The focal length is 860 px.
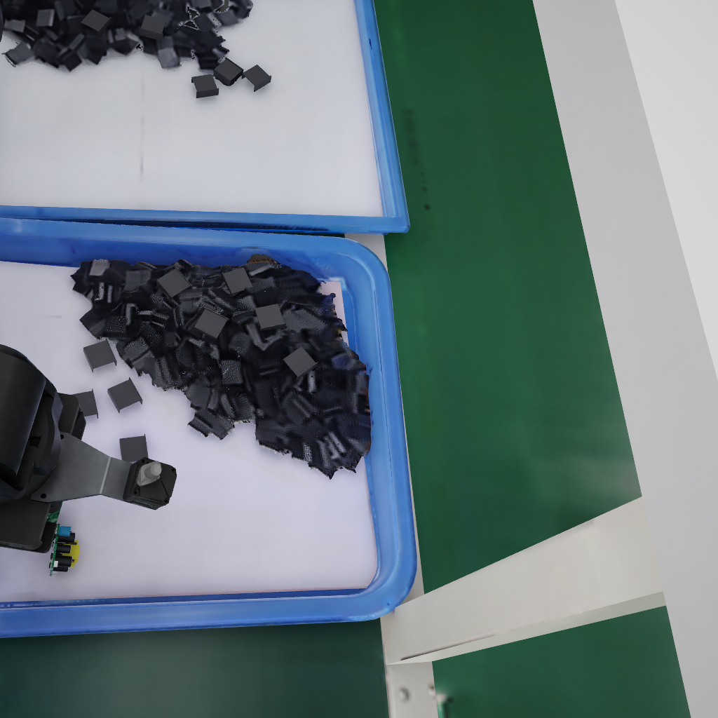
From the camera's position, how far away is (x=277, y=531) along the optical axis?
70.6cm

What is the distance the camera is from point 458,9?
1.016 metres

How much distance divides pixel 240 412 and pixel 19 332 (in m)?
0.196

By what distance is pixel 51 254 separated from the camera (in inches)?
29.63

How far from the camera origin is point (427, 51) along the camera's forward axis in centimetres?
97.7

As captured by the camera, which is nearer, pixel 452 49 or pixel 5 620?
pixel 5 620

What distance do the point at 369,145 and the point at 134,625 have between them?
516mm

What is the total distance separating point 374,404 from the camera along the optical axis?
2.467 ft

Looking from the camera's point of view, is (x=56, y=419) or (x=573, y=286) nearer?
(x=56, y=419)

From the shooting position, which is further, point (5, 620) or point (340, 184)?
point (340, 184)

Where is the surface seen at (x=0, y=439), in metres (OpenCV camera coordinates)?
(-0.190, 0.043, 0.455)

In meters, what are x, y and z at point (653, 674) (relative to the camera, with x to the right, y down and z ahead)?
(0.254, 0.272, 0.739)

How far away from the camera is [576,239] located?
915 millimetres

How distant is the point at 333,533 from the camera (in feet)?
2.346

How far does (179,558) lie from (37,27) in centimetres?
53.3

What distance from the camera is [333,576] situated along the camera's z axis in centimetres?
70.0

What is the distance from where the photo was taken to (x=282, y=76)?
90.0 centimetres

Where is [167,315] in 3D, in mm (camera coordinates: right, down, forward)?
(-162, -37, 726)

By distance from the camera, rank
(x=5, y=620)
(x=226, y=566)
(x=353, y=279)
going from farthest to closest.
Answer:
(x=353, y=279)
(x=226, y=566)
(x=5, y=620)

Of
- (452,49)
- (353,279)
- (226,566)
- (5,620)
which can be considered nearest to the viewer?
(5,620)

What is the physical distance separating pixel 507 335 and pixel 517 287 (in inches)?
2.31

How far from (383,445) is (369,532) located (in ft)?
0.242

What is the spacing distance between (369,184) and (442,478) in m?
0.303
